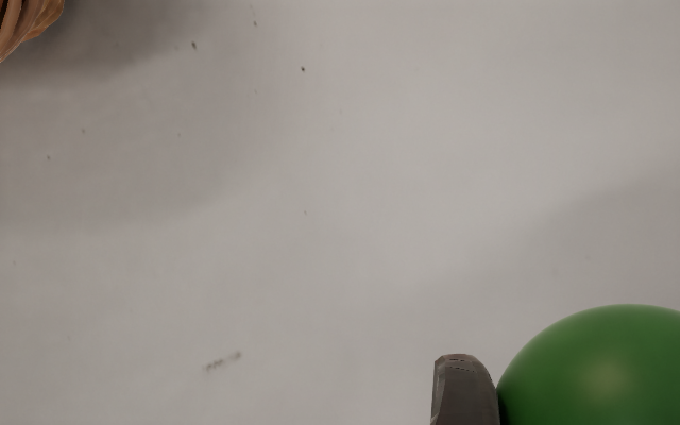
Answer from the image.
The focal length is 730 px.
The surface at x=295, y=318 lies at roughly 21.3 centimetres from the camera.
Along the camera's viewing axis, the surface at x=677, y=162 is 20.9 centimetres out.
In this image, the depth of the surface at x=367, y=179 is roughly 21.6 centimetres.
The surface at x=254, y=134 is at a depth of 22.0 centimetres.
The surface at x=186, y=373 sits 21.3 centimetres from the camera.
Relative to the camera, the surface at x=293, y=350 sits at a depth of 21.2 centimetres.
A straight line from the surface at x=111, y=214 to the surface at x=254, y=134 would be 5.0 centimetres long.
